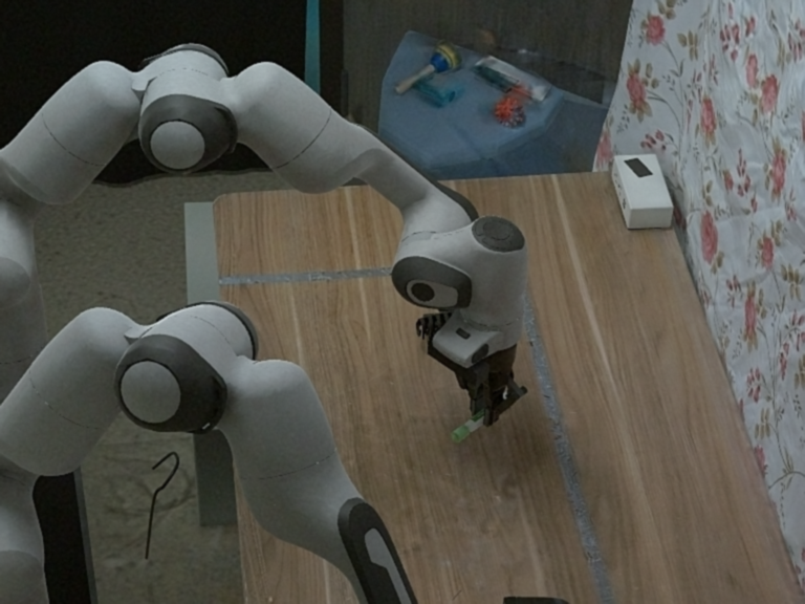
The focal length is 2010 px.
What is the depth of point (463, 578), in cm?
269.5
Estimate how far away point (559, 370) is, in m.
2.995
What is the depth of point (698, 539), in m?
2.754
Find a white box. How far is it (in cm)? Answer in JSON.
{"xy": [648, 182], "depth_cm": 325.5}
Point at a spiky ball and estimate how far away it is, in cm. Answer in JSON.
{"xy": [509, 109], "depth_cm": 422.6}
